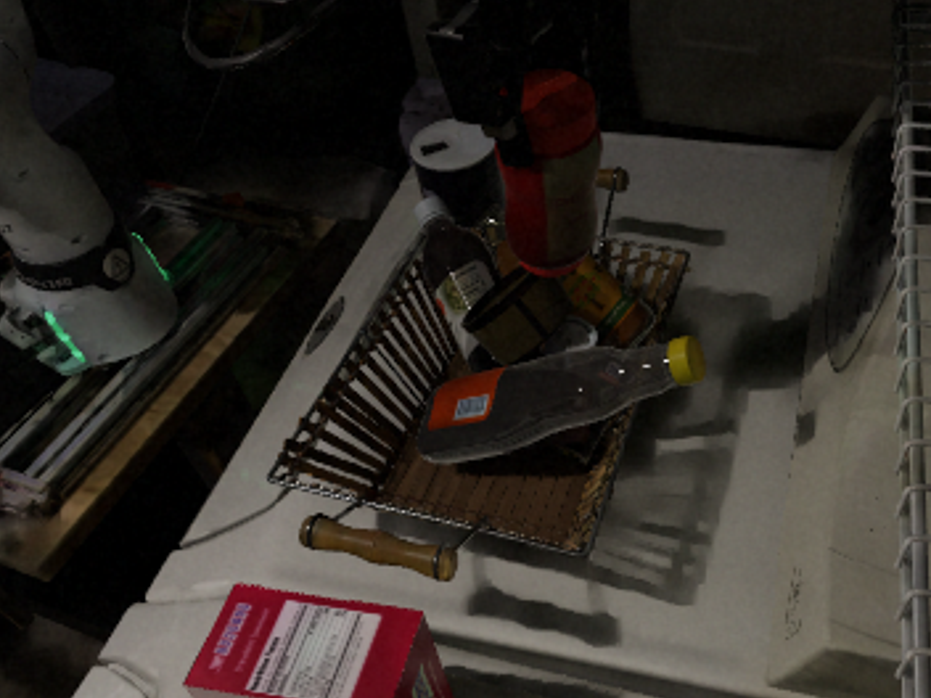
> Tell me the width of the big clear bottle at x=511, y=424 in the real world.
~0.070 m
